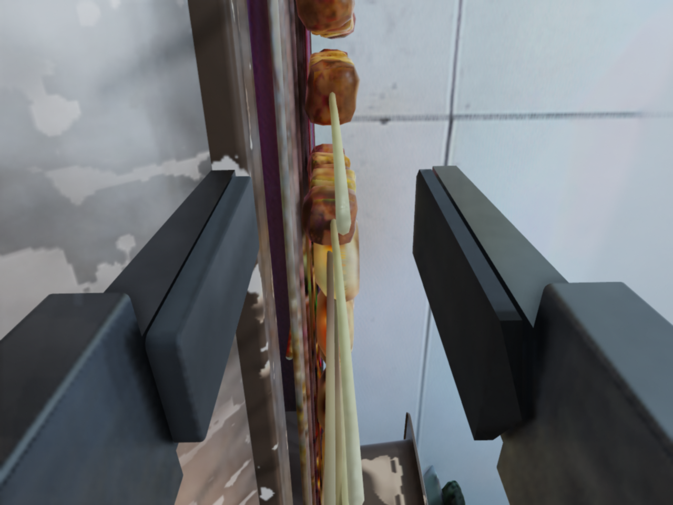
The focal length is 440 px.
Between point (417, 489) and point (41, 243), the object deeper in the scene is point (417, 489).
The depth of point (146, 148) is 10.7cm.
The segment joining point (82, 69) and point (172, 178) has a length of 3.1cm.
